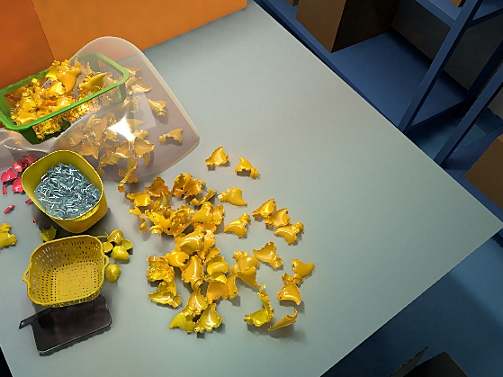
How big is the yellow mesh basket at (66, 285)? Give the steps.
Real size ~ 18.9 cm
Edges: (23, 280), (109, 263)
Size in pixels = sqrt((109 - 23)**2 + (280 - 263)**2) = 88 px
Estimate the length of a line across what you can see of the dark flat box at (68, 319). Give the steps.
Real size ~ 8.3 cm
Edges: (64, 307), (77, 340)
Size in pixels = sqrt((77 - 64)**2 + (340 - 307)**2) = 35 px
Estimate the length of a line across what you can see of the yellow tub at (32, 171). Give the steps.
Real size ~ 22.0 cm
Edges: (38, 160), (98, 220)
Size in pixels = sqrt((98 - 38)**2 + (220 - 160)**2) = 85 px
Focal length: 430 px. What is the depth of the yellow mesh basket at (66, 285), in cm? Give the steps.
Distance = focal length * real size / size in pixels = 430 * 18.9 / 88 = 92.4 cm
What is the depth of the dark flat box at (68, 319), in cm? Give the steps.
Distance = focal length * real size / size in pixels = 430 * 8.3 / 35 = 102.0 cm
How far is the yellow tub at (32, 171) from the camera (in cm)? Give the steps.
Distance = focal length * real size / size in pixels = 430 * 22.0 / 85 = 111.3 cm
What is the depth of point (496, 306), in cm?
179.9
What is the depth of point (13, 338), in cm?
95.0
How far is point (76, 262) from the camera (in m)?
1.043
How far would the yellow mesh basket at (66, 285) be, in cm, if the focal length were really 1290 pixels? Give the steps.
Distance = focal length * real size / size in pixels = 1290 * 18.9 / 88 = 277.1 cm
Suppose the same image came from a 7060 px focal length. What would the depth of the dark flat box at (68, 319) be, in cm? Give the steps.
Distance = focal length * real size / size in pixels = 7060 * 8.3 / 35 = 1674.2 cm
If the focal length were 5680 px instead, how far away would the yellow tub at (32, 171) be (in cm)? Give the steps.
Distance = focal length * real size / size in pixels = 5680 * 22.0 / 85 = 1470.1 cm
